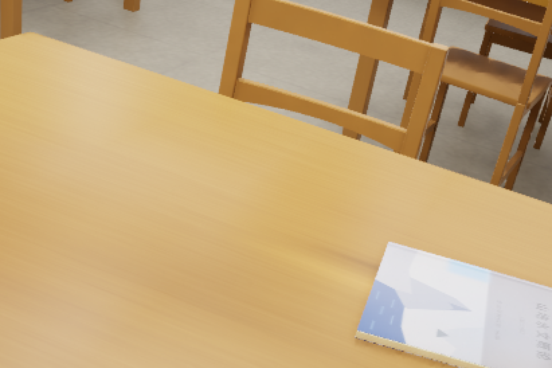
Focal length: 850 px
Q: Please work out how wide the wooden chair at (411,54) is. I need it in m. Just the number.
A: 0.18
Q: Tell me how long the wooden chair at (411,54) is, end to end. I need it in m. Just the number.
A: 0.37
